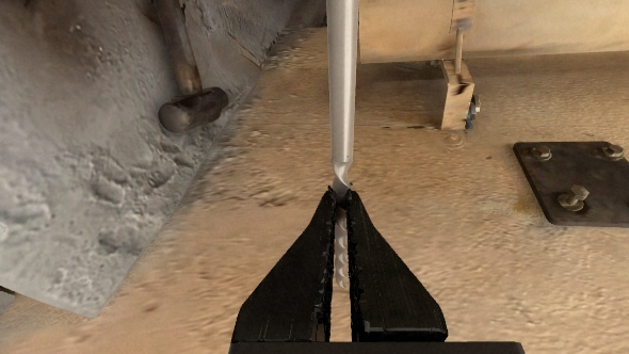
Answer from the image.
(1) I need the approach-axis distance from the fingertips to the black metal wall plate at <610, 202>.
Solution: 3 inches
(2) I need to line up with the wooden handled hammer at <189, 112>. How far sideways?
Solution: Left: 7 inches
(3) By how much should the gripper move forward to bring its tips level with the protruding hex bolt at <579, 196>?
Solution: 3 inches
